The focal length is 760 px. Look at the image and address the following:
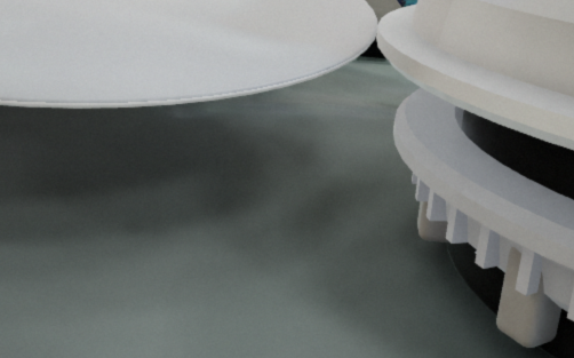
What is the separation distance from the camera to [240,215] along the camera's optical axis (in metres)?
0.187

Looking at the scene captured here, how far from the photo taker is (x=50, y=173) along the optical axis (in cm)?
20.4

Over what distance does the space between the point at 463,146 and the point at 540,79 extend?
34 mm

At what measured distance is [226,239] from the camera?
174mm

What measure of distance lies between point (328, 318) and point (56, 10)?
0.114m

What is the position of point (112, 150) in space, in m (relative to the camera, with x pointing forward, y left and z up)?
(0.224, 0.051, 0.008)

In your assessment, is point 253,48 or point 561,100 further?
point 253,48

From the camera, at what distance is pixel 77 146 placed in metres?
0.225

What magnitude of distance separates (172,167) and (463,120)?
0.085m

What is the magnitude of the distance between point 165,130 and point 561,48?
6.08 inches

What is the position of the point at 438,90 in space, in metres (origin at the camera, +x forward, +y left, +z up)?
(0.126, -0.025, 0.015)

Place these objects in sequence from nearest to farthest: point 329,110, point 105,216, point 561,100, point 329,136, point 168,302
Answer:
point 561,100
point 168,302
point 105,216
point 329,136
point 329,110

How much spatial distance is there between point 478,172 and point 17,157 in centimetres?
13.5

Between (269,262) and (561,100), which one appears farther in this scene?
(269,262)

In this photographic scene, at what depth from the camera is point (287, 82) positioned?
0.560 ft

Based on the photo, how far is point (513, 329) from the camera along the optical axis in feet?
0.438

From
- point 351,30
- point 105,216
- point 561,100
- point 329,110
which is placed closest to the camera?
point 561,100

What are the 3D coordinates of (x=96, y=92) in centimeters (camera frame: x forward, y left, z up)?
(15.5, 3.9, 1.8)

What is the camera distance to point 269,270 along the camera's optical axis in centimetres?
16.2

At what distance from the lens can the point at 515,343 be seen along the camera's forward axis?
0.141 meters

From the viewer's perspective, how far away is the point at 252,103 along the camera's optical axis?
11.08 inches

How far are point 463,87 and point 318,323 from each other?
53mm

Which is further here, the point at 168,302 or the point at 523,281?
the point at 168,302
